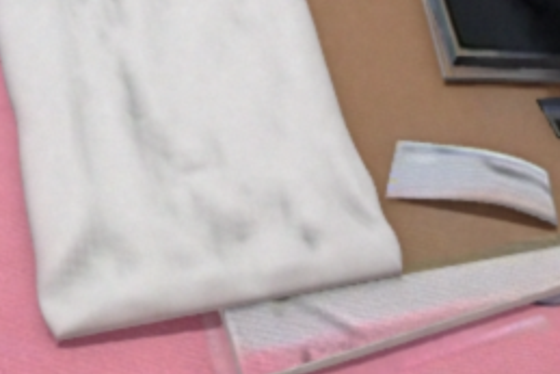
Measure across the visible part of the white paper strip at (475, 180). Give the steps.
Physical size ≈ 11.4 cm
Opposite edges: (391, 166), (553, 193)
Size in the image = √((553 - 391)² + (193 - 166)²) = 164 px
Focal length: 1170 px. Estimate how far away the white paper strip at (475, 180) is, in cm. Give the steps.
Depth = focal length × physical size / size in the image = 1170 × 11.4 / 164 = 81.3 cm
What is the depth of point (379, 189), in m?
0.781
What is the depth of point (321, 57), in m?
0.820
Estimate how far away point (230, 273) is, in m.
0.695
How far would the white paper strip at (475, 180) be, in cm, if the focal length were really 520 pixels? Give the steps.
Depth = focal length × physical size / size in the image = 520 × 11.4 / 164 = 36.1 cm
